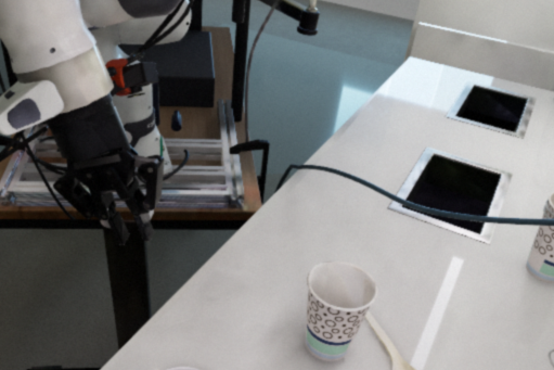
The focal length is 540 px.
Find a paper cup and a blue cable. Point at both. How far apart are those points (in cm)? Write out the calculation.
Paper cup: at (325, 331), depth ≈ 68.6 cm
Blue cable: at (504, 220), depth ≈ 69.2 cm
Difference across the image ≈ 26.9 cm
Depth difference = 69.2 - 68.6 = 0.6 cm
Straight-line distance = √(difference across the image² + depth difference²) = √(26.9² + 0.6²) = 26.9 cm
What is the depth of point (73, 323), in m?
1.868
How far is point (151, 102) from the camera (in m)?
1.077
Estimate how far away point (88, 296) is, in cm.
197.4
